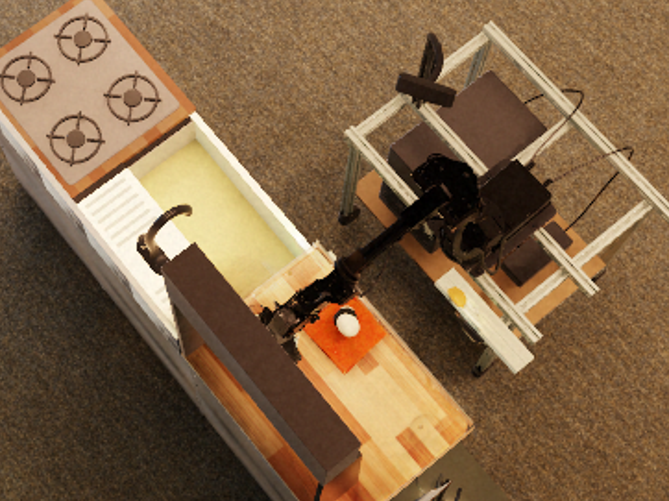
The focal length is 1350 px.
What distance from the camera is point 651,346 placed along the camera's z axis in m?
2.800

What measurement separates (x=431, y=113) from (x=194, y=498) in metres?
0.897

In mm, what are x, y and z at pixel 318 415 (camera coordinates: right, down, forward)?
(-20, 207, 1711)

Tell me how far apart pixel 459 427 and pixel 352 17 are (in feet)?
3.762

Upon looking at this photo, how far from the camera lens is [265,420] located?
7.164ft

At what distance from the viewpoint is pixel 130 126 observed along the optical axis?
232.4 cm

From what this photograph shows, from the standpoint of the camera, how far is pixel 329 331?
7.303 feet

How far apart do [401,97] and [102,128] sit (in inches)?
20.96

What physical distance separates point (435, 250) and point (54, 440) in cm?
84.4

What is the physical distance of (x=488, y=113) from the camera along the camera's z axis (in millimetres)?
2463

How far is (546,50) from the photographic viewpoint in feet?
9.829

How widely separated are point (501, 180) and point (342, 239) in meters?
0.630

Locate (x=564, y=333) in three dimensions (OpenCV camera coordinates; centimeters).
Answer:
(46.7, 16.8, 279.9)

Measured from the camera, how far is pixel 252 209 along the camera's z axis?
7.866ft

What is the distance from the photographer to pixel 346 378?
221.2cm

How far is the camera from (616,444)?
2735 mm

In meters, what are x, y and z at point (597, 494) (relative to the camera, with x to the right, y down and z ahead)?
(0.512, 0.475, 2.702)

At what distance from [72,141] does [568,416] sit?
1142mm
